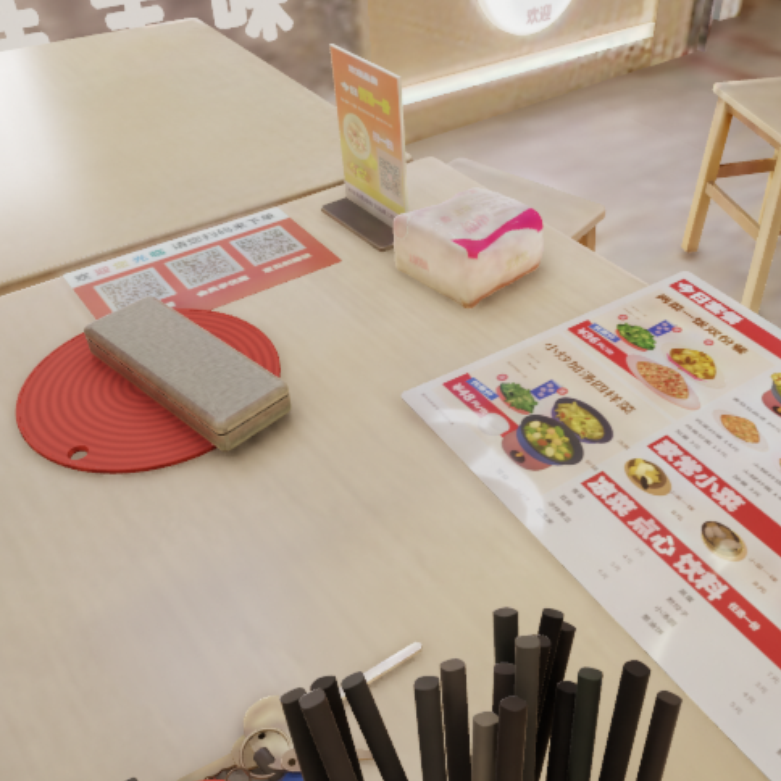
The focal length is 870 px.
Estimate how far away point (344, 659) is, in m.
0.462
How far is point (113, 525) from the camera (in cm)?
52.7
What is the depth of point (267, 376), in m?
0.596
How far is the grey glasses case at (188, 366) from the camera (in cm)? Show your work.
Real span ≈ 6.2 cm
Opposite edges: (161, 404), (212, 334)
Apparent span = √((212 - 161)² + (404 - 334)²) = 87 px
Depth = focal length × real span / apparent span = 870 × 6.2 / 87 = 62.0 cm
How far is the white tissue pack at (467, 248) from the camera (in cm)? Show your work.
Real span ≈ 12.6 cm
Opposite edges: (405, 272), (541, 221)
Apparent span = √((541 - 405)² + (272 - 221)²) = 145 px
Depth = focal length × real span / apparent span = 870 × 12.6 / 145 = 75.6 cm
